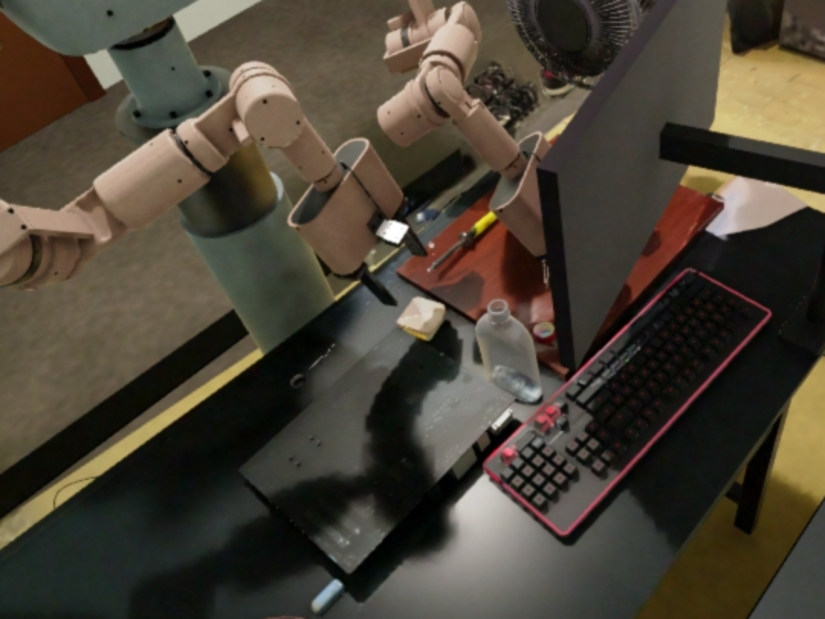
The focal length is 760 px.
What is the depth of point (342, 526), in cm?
92.1
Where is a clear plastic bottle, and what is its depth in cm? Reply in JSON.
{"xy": [495, 327], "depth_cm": 94.6}
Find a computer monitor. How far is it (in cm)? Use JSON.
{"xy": [643, 124], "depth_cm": 90.0}
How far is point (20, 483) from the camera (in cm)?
192.1
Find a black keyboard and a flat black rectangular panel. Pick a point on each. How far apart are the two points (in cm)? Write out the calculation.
Black keyboard: pixel (550, 471), depth ≈ 94.2 cm
Flat black rectangular panel: pixel (370, 437), depth ≈ 100.4 cm
Offset across the image ≈ 23.8 cm
Depth offset = 100.4 - 94.2 = 6.2 cm
Straight-line distance = √(offset across the image² + depth offset²) = √(23.8² + 6.2²) = 24.6 cm
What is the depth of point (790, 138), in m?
2.440
